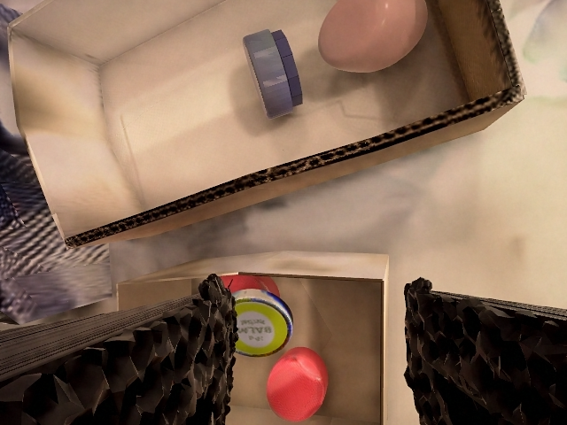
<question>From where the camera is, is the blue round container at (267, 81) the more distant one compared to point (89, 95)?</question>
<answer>no</answer>
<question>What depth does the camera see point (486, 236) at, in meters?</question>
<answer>That's 0.175 metres.</answer>
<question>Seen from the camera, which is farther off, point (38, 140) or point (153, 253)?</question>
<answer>Point (153, 253), it's more distant.</answer>
